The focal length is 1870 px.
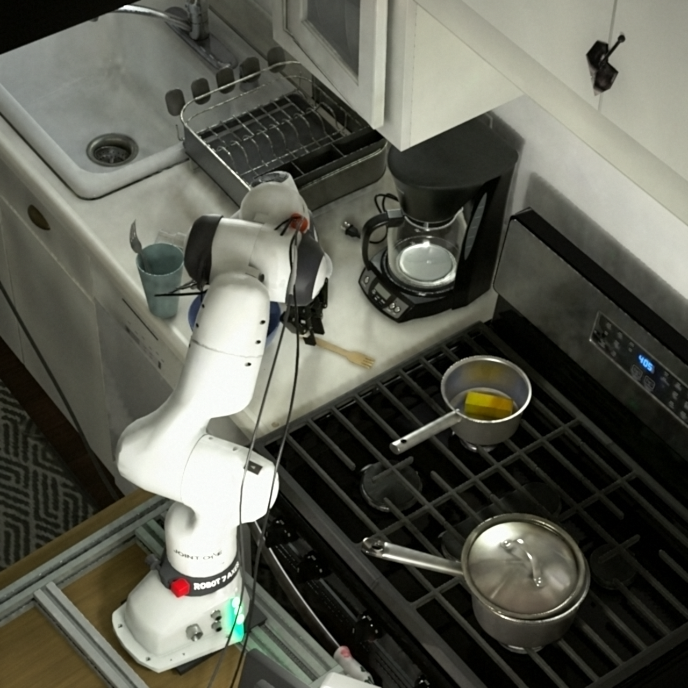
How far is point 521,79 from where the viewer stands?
274.4 centimetres

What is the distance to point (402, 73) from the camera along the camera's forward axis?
302.1 centimetres

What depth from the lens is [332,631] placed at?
3305 mm

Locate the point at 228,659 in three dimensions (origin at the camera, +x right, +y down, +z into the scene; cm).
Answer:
(-18.6, 50.9, 302.3)

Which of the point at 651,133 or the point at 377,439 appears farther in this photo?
the point at 377,439

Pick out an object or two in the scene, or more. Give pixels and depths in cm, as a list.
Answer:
- stove grate (353, 394): 334.2 cm
- steel pot lid (538, 556): 295.4 cm
- glass cabinet door (335, 37): 314.8 cm
- grey dish rack (198, 145): 371.1 cm
- small steel pot (489, 372): 331.6 cm
- wooden utensil (355, 355): 345.2 cm

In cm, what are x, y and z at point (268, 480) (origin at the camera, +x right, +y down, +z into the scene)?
(-11.1, 20.1, 275.7)

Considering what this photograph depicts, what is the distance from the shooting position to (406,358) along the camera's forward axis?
3.45 metres

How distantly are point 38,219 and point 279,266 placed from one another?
1244 millimetres

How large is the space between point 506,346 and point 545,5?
944 mm

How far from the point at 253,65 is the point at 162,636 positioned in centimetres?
138.5

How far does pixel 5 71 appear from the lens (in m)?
4.16

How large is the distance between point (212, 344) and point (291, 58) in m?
1.45

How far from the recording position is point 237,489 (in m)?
2.74

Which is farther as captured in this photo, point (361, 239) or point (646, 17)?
point (361, 239)

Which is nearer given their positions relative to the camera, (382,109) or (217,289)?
(217,289)

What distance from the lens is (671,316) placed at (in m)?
3.26

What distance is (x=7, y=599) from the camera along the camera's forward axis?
3.06m
